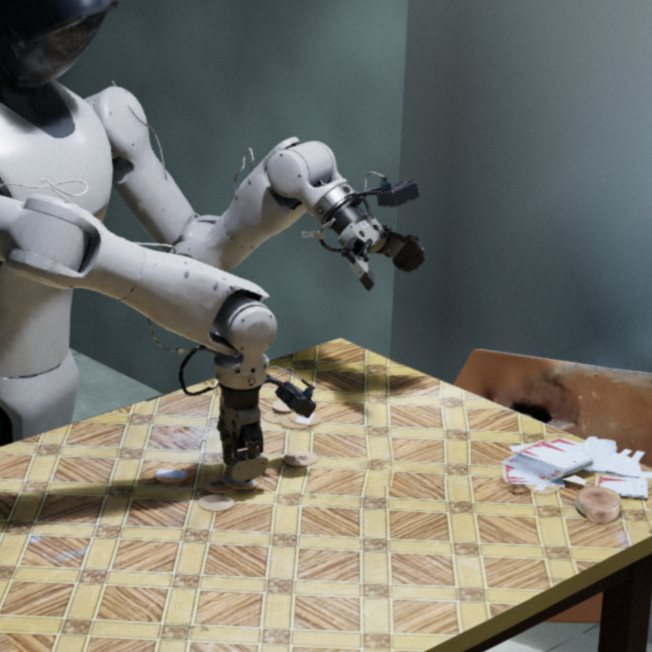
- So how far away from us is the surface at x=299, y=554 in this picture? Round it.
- 8 ft
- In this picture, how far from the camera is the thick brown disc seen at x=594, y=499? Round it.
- 9 ft
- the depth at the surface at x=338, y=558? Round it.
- 8 ft
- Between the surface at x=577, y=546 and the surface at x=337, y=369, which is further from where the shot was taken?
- The surface at x=337, y=369
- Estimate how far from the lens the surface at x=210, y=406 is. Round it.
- 10 ft
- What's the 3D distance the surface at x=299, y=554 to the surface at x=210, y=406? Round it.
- 2 ft
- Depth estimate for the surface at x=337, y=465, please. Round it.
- 9 ft
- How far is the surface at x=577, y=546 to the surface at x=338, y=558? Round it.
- 1 ft
